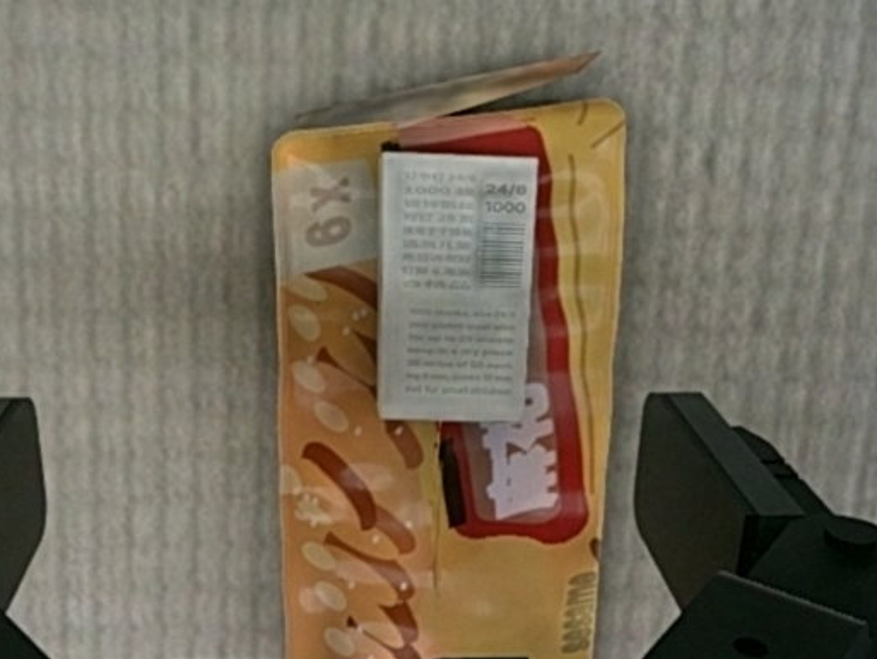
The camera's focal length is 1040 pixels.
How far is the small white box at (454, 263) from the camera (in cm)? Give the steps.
Real size: about 5.4 cm
Edge pixels: (448, 420), (459, 156)
Size in pixels = sqrt((459 - 448)^2 + (420 - 156)^2) = 264 px
Depth = focal length * real size / size in pixels = 1040 * 5.4 / 264 = 21.3 cm
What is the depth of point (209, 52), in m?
0.23
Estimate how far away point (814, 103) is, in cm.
24.1
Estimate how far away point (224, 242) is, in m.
0.24
